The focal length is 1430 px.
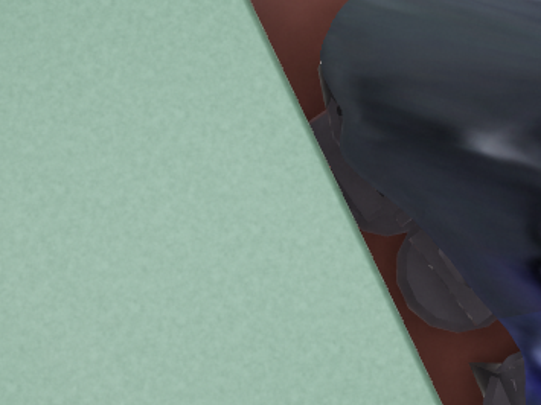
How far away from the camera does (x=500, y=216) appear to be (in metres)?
0.66

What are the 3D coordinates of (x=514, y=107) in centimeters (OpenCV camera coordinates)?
(11.4, -4.4, 66.2)

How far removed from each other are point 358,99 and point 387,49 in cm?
2.7

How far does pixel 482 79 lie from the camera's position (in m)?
0.66

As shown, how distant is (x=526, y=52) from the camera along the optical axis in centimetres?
64.4

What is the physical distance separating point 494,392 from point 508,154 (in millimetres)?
110

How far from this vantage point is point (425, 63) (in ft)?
2.19

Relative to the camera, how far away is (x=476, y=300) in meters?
0.67

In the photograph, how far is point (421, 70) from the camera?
66.9cm

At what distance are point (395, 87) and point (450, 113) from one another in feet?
0.10

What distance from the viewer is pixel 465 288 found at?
674 mm

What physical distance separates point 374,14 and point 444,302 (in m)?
0.14

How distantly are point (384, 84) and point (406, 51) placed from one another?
20mm

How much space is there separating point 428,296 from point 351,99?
3.99 inches

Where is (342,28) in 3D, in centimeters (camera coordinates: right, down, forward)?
(3.4, -8.2, 67.0)

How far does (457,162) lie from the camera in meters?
0.67

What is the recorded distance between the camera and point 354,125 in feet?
2.21

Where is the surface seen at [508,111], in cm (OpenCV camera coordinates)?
(11.1, -4.2, 66.2)
